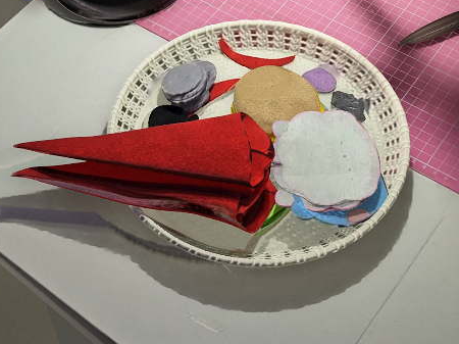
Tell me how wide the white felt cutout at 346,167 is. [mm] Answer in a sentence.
The real width of the white felt cutout at 346,167 is roughly 87 mm.
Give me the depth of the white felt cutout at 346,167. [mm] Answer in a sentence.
Looking through the camera, the white felt cutout at 346,167 is about 732 mm away.
